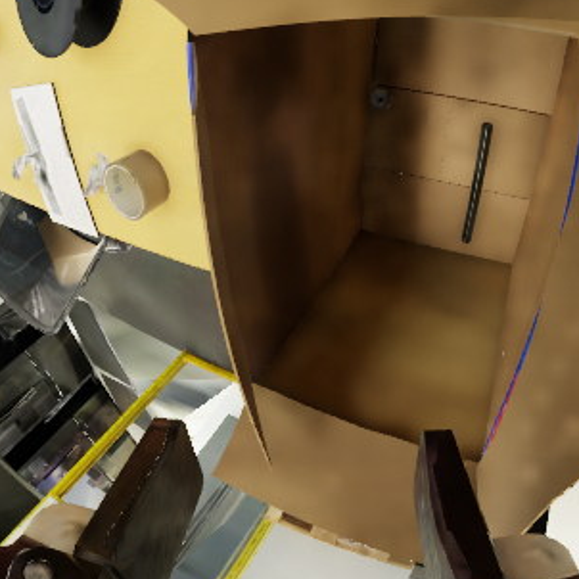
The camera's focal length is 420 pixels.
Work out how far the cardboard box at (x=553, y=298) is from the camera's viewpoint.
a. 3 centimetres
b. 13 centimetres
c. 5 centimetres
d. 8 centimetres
b. 13 centimetres
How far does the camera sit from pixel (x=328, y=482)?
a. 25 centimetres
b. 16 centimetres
a. 25 centimetres
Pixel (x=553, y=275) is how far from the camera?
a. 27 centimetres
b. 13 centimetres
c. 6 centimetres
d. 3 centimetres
b. 13 centimetres
